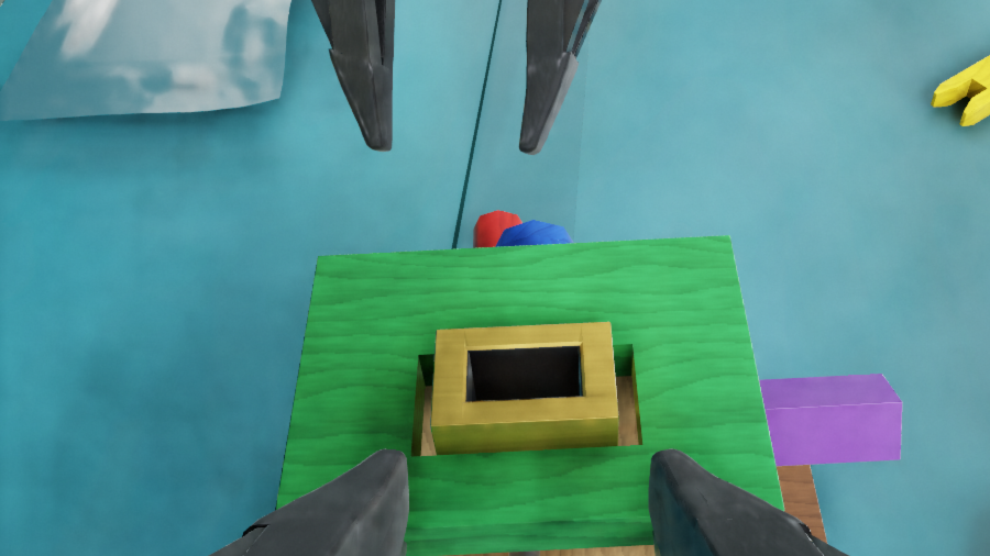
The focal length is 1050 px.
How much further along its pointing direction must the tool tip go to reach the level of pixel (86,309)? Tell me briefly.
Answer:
Roughly 183 millimetres.
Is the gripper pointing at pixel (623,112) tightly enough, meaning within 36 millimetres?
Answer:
No.
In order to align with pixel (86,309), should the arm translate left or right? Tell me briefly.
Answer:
Left.
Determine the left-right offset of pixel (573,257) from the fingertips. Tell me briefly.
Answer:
Roughly 7 millimetres right.
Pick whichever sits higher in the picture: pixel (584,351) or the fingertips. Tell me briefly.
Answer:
Pixel (584,351) is higher in the picture.
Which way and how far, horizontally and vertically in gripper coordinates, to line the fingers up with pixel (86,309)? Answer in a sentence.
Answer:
The gripper should go 155 millimetres left and 92 millimetres down.
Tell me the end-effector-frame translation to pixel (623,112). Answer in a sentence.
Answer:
Measured from the fingertips in the gripper frame, pixel (623,112) lies 28 millimetres right, 54 millimetres down and 266 millimetres forward.
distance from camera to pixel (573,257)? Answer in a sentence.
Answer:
Pixel (573,257) sits about 200 millimetres away.
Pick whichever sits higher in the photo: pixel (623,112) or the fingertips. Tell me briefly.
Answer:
Pixel (623,112) is higher in the photo.
